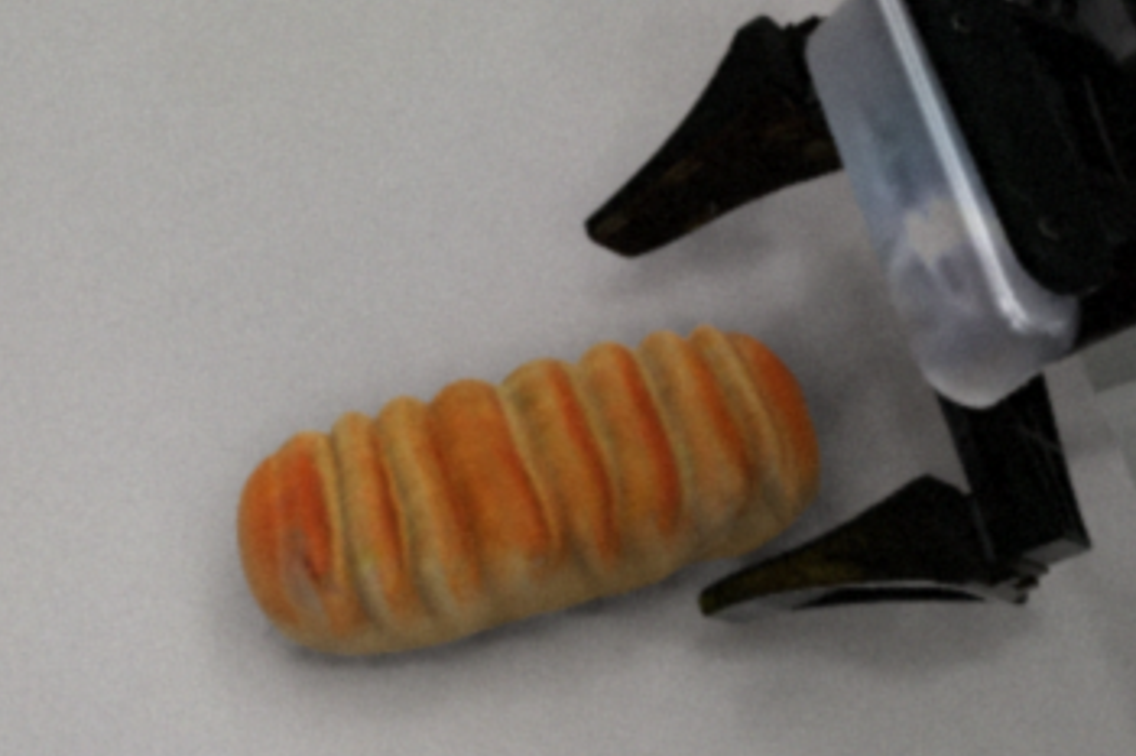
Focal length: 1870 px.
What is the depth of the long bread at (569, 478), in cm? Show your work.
Physical span ~ 15.1 cm
Endpoints: (243, 569), (808, 412)
Span in pixels = sqrt((808 - 243)**2 + (569 - 412)**2) = 586 px
Distance = focal length * physical span / span in pixels = 1870 * 15.1 / 586 = 48.2 cm
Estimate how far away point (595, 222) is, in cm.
49.2
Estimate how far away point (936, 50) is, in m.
0.359
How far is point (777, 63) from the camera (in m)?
0.453
